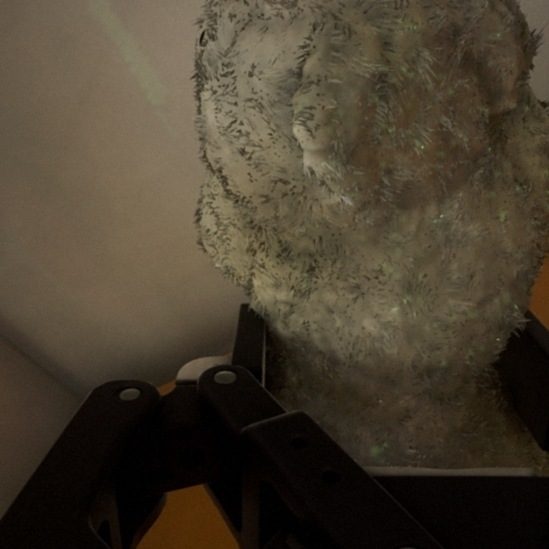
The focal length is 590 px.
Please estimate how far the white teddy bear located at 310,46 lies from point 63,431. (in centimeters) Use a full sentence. From the white teddy bear located at 310,46 to point 63,431 it is 7.8 cm.
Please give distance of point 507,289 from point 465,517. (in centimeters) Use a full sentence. Between point 507,289 and point 465,517, the distance is 6.4 cm.
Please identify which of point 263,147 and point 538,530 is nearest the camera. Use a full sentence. Of point 263,147 and point 538,530, the one in front from the camera's view is point 538,530.
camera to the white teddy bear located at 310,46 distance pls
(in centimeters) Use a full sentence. The distance between the lens and the white teddy bear located at 310,46 is 9.7 cm.
